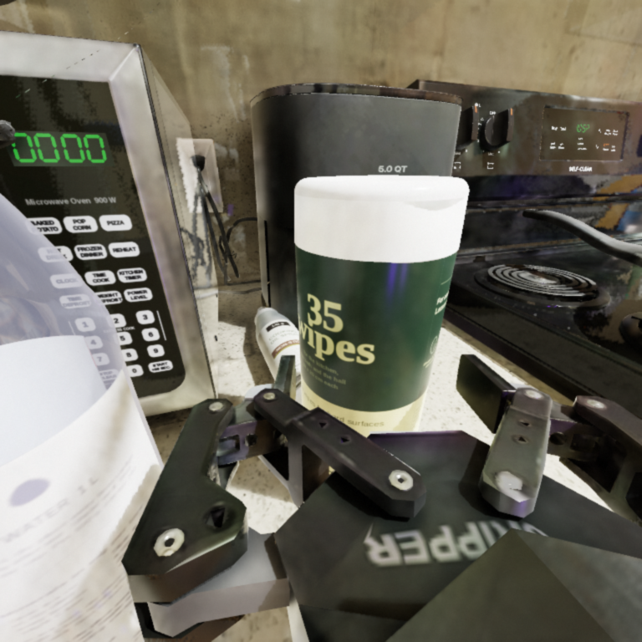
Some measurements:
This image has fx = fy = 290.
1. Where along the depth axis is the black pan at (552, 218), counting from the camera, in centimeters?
46.3 centimeters
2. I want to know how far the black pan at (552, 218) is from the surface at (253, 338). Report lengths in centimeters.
50.3 centimeters
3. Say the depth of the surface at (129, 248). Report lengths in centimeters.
19.3 centimeters
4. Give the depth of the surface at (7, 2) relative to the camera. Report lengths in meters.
0.076 meters
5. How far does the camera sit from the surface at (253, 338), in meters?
0.426 meters
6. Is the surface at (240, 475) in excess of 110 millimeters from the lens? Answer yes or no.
Yes
